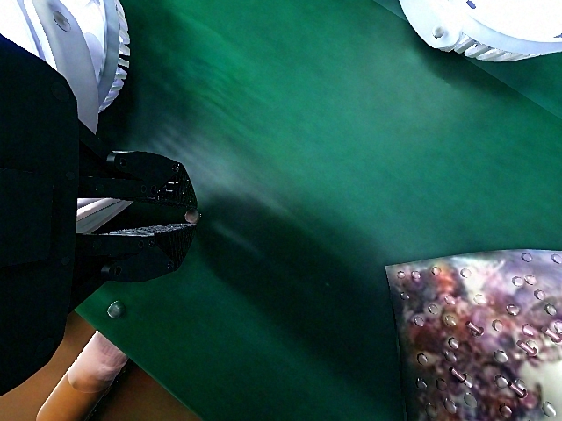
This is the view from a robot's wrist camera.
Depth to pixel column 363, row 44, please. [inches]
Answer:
roughly 7.8 inches
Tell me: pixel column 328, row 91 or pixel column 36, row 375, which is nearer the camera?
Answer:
pixel column 328, row 91
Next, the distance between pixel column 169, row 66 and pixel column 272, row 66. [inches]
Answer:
roughly 3.8 inches
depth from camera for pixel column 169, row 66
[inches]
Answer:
roughly 8.4 inches
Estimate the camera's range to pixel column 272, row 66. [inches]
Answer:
roughly 8.0 inches
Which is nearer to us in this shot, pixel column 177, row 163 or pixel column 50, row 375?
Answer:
pixel column 177, row 163
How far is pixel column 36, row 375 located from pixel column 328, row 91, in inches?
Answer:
roughly 24.6 inches
